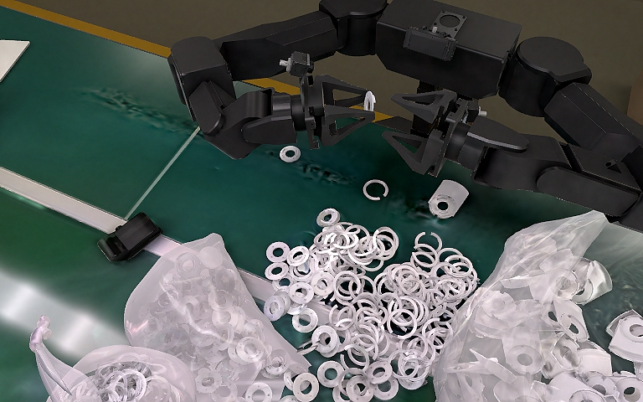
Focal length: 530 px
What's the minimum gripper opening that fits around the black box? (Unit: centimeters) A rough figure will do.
Looks like 6 cm.
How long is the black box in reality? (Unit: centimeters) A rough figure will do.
I make the black box about 11 cm.
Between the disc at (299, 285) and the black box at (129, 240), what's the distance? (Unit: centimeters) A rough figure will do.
Somewhere around 35 cm.
